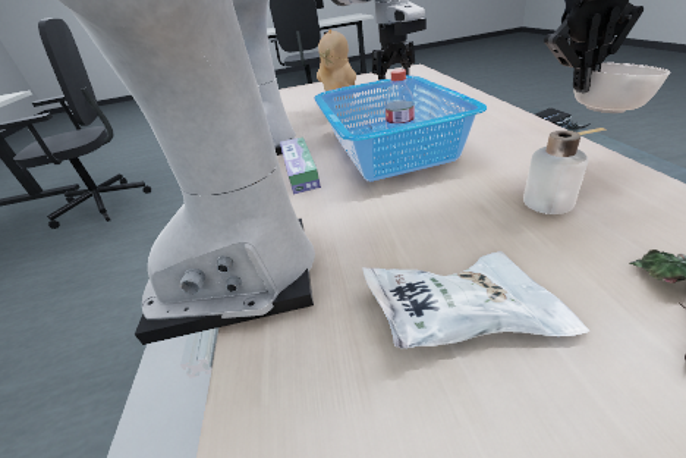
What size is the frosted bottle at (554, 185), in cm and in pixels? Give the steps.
Real size ≈ 8.4 cm
Opposite edges: (548, 214), (560, 157)
Size in the image = √((560 - 548)² + (214 - 157)²) = 58 px
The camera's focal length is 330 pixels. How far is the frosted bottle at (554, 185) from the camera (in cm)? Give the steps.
Depth = focal length · real size / size in the image = 330 · 8.4 / 58 = 47.8 cm
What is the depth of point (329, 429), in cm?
29.2
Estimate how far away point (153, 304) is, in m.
0.41
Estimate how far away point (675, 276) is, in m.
0.35
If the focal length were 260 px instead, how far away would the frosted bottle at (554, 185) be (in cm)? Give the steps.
Depth = focal length · real size / size in the image = 260 · 8.4 / 58 = 37.7 cm
